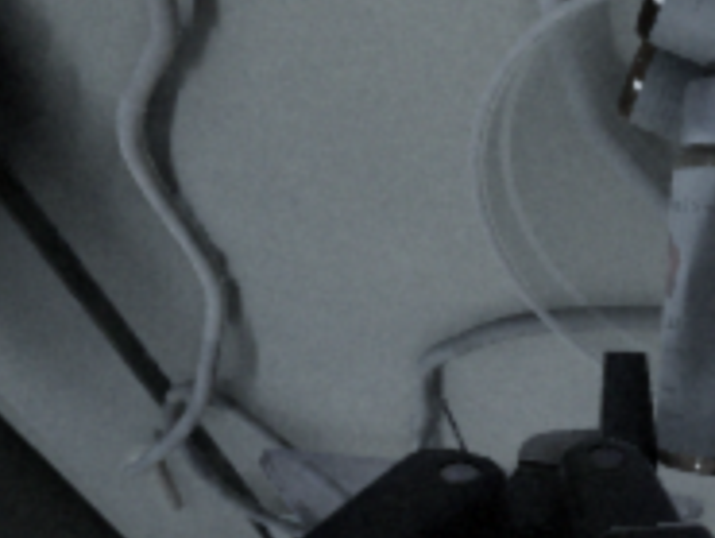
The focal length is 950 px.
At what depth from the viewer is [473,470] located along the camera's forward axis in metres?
0.117

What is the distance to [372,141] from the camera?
0.294 metres

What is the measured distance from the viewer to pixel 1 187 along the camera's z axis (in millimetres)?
431

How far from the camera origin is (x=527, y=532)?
114mm

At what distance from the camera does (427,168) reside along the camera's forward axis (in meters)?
0.292

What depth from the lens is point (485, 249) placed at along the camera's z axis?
30.9 cm

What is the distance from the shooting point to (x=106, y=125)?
1.163 feet
